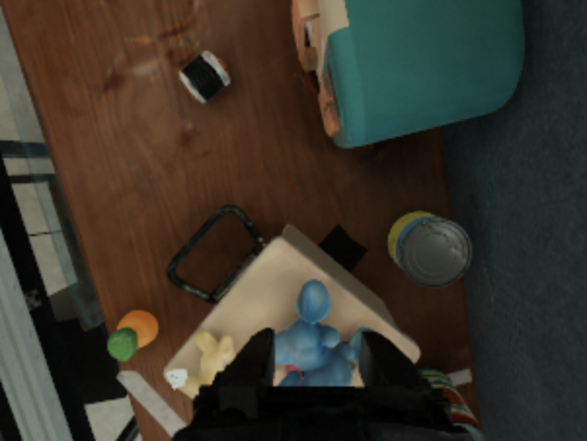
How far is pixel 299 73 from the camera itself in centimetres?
31.8

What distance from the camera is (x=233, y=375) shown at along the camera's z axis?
127 mm

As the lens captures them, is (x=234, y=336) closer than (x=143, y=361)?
Yes

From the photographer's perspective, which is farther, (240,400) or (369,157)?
(369,157)

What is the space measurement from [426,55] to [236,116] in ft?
0.656

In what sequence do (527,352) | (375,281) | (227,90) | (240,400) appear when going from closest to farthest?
(240,400) < (527,352) < (227,90) < (375,281)

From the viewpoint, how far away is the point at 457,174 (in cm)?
30.8

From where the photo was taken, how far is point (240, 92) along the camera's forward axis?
32.4 cm

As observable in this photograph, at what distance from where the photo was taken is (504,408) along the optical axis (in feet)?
1.009

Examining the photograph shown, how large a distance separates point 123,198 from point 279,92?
0.192 m

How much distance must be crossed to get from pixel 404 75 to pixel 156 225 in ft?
0.917

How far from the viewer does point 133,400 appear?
387mm

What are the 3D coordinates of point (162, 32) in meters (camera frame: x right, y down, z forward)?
(-0.122, -0.179, 0.319)

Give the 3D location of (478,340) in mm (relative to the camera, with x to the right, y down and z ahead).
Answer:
(196, 125, 336)

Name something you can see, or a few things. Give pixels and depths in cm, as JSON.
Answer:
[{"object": "tin can", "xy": [428, 254], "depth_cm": 28.9}, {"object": "orange green toy", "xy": [123, 346], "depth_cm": 32.9}, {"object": "drawer", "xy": [195, 237], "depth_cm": 31.0}]

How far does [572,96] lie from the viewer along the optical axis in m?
0.158

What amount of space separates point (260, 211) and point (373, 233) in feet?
0.392

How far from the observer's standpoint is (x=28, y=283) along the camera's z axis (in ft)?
1.307
